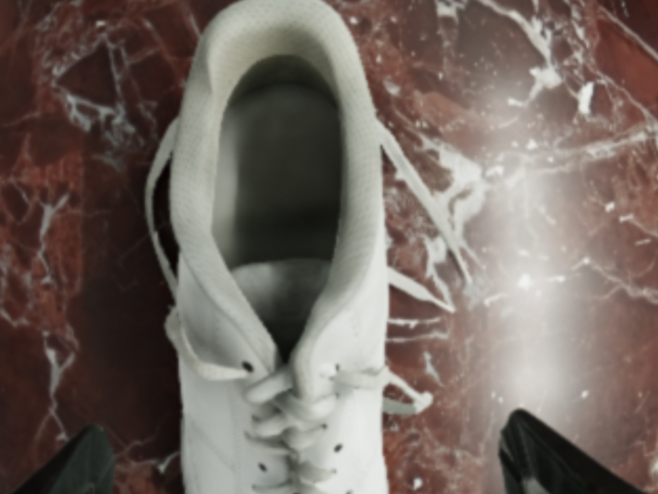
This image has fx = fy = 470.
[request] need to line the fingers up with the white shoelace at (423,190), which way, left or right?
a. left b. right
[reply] b
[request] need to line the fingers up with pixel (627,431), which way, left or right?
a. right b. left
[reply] a
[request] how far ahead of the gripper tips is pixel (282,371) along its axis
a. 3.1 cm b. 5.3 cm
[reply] a
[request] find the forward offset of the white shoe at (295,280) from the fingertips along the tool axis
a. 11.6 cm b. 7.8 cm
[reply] b
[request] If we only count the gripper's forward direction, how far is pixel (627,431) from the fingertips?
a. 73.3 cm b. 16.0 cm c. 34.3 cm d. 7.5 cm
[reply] d
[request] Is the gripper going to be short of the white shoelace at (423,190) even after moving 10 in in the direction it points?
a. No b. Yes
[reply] a
